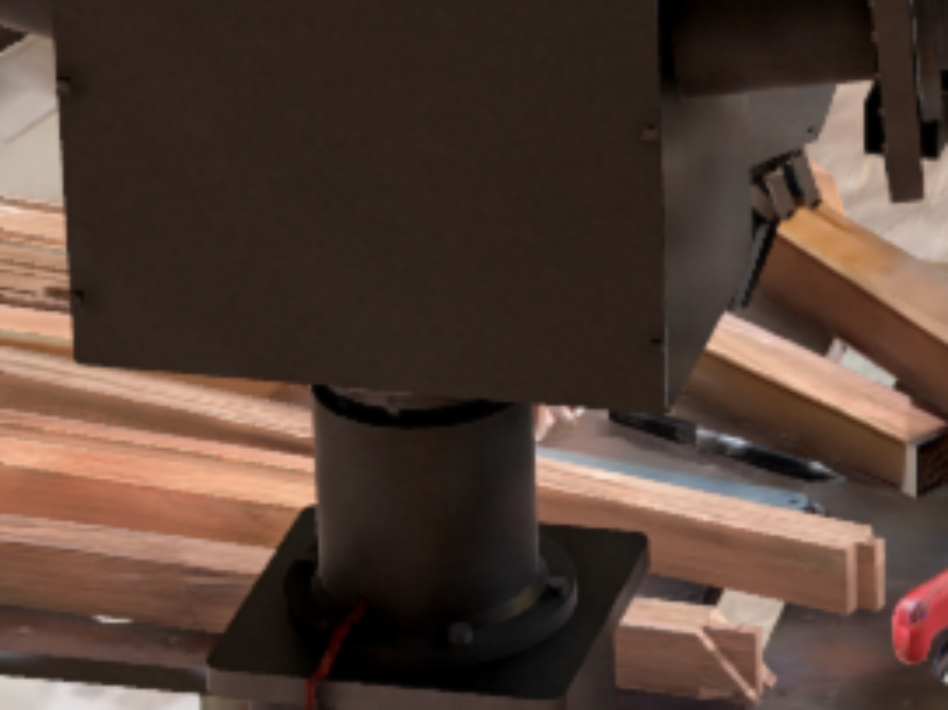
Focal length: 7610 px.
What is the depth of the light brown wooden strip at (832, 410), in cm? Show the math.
Actual span ≈ 4.6 cm
Opposite edges: (814, 450), (851, 371)
Apparent span = √((851 − 814)² + (450 − 371)²) = 87 px
Depth = focal length × actual span ÷ apparent span = 7610 × 4.6 ÷ 87 = 402.4 cm
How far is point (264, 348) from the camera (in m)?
3.38
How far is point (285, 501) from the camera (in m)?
3.72
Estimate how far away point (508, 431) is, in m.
3.44
